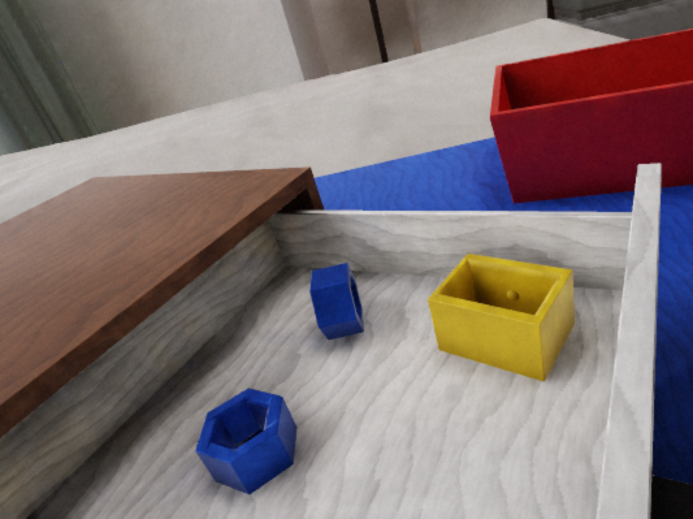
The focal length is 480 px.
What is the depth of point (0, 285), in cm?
15.3
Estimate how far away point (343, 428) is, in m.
0.124
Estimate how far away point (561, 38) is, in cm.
69.4
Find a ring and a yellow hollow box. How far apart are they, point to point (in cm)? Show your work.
Ring: at (221, 420), depth ≈ 12.1 cm
Yellow hollow box: at (528, 331), depth ≈ 11.5 cm
Difference across the image ≈ 7.8 cm
Depth difference = 12.1 - 11.5 = 0.6 cm
Total distance = √(difference across the image² + depth difference²) = √(7.8² + 0.6²) = 7.8 cm
